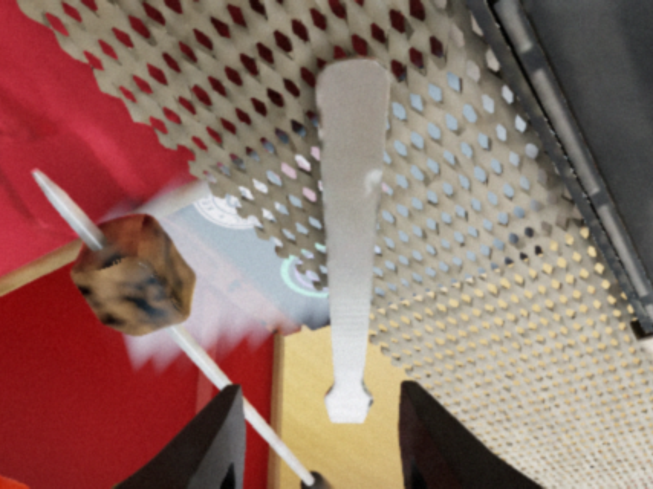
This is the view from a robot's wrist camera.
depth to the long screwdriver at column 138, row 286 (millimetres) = 99
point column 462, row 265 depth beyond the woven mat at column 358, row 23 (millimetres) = 40
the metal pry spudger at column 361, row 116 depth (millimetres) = 82
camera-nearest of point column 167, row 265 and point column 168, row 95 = point column 168, row 95
